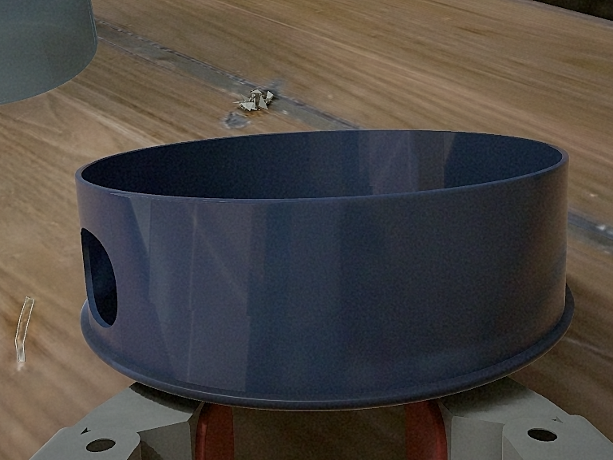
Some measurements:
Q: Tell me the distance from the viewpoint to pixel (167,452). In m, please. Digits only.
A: 0.137
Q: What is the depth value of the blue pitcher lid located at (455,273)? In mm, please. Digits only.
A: 129
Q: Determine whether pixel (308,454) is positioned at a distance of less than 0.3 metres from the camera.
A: Yes.
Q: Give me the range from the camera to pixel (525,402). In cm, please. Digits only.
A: 14.3
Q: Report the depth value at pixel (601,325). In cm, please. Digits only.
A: 24.0
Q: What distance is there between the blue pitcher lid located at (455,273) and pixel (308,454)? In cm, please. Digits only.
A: 10.2
